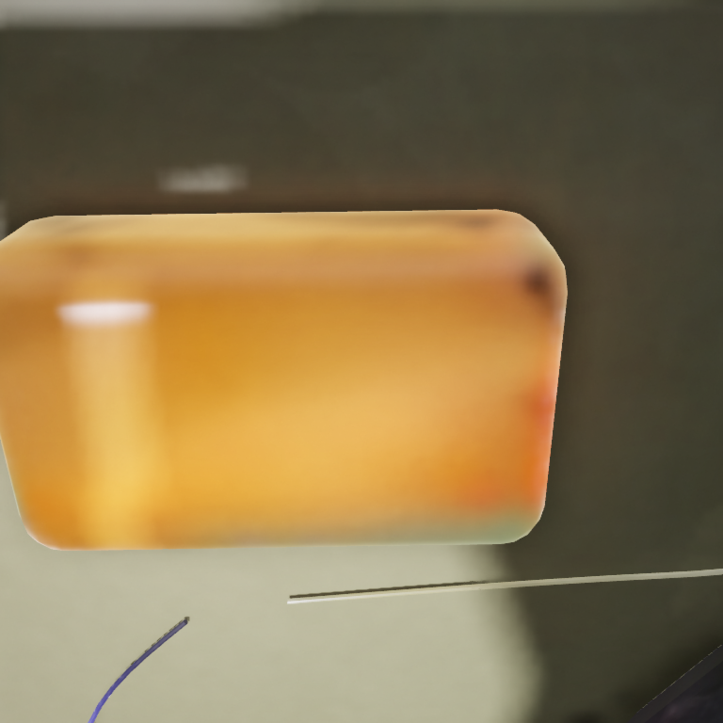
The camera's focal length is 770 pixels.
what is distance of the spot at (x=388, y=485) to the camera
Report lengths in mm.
90 millimetres
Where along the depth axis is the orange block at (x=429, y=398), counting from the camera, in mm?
85 millimetres
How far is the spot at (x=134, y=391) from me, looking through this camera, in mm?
84 millimetres
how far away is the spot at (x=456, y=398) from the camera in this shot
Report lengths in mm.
85 millimetres
